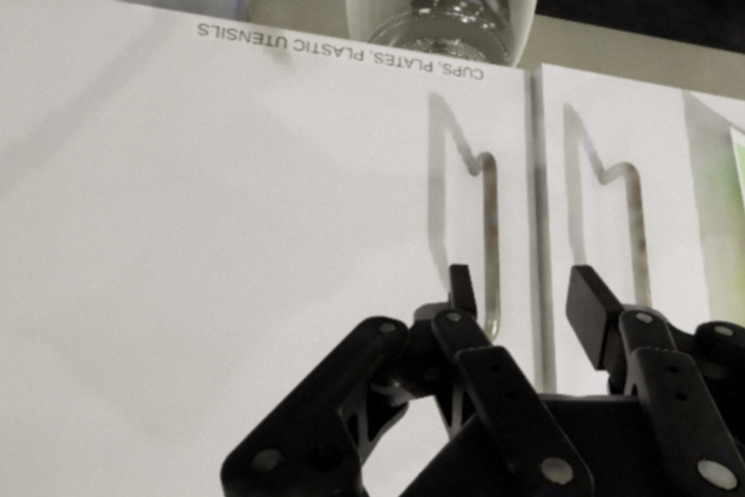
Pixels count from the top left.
Input: Estimate the left/right move needed to align the gripper with the spot at pixel [103, 100].
Output: 20.3cm left
Input: Vertically, in the tool's frame, how far is it from the tool tip's line to the spot at pixel [735, 317]?
Output: 6.8cm down
Input: need to line the fingers up with the spot at pixel [735, 317], which way, left or right?
Output: right
Input: Going by the picture from the wrist, should the gripper shift up or shift down to point at the spot at pixel [103, 100]?
Output: up
Input: Would the spot at pixel [103, 100] remain out ahead of the end effector after it moves 6cm forward?
Output: yes
Input: Tool tip moves 20cm along its heading. Still short of the spot at pixel [735, 317] afterwards?
Output: no
